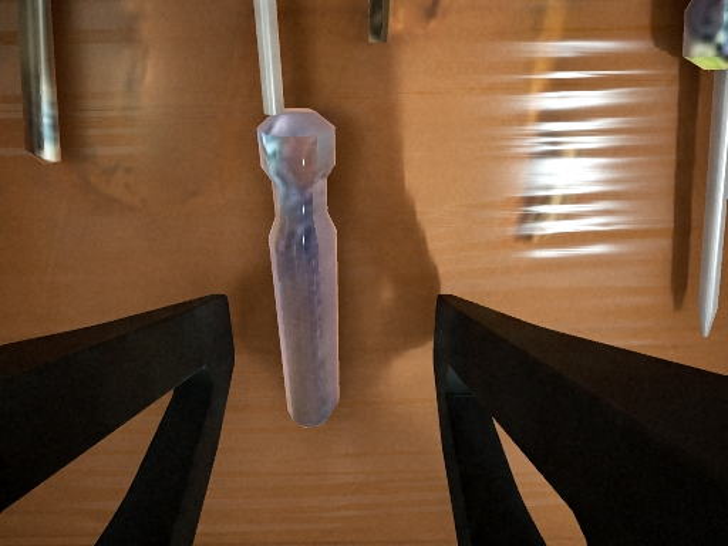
**Question:** Camera-to-purple clear handled screwdriver at (302, 320) range?
**Answer:** About 87 millimeters.

**Question:** How far does the camera sit from the spot at (314, 188)?
**Answer:** About 81 millimeters.

**Question:** depth from camera for the spot at (279, 182)
**Answer:** About 78 millimeters.

